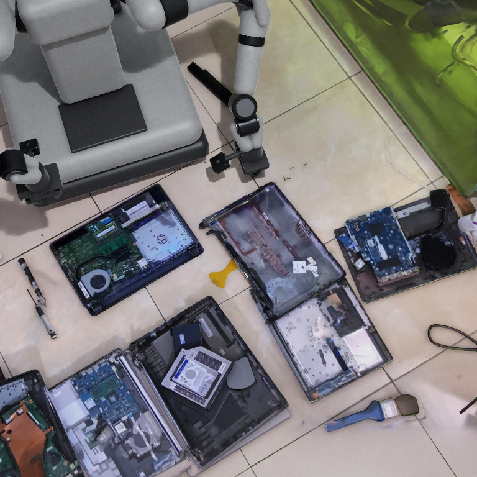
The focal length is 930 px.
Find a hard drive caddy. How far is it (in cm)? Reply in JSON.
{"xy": [197, 374], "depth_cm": 222.0}
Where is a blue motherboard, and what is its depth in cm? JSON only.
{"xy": [383, 247], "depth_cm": 236.9}
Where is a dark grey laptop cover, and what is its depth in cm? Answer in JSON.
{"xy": [282, 240], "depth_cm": 239.9}
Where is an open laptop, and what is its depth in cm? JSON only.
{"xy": [422, 220], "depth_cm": 241.0}
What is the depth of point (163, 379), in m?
2.25
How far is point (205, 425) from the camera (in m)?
2.19
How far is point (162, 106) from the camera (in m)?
2.37
